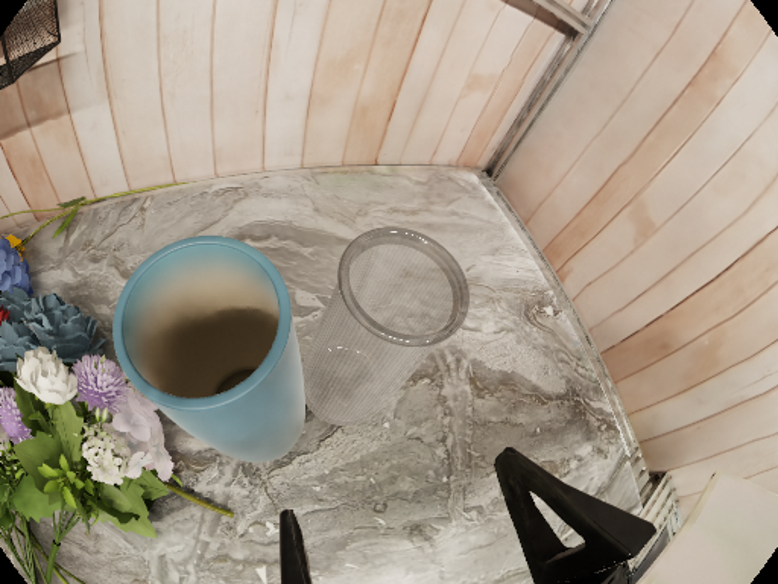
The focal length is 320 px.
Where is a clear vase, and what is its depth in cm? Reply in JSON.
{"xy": [380, 269], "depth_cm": 19.6}
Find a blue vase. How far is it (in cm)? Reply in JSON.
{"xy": [196, 327], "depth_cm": 16.8}
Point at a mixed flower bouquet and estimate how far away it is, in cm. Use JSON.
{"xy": [135, 484], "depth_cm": 17.1}
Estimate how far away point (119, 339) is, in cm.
8.1
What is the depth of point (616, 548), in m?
0.06
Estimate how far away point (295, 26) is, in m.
0.29
